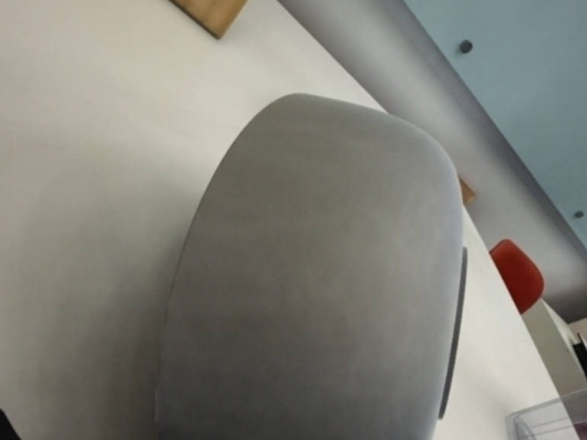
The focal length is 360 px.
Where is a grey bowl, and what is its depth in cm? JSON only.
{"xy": [324, 410], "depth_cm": 7.7}
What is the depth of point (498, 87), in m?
0.82
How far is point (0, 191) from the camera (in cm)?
15.0
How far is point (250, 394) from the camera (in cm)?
7.8
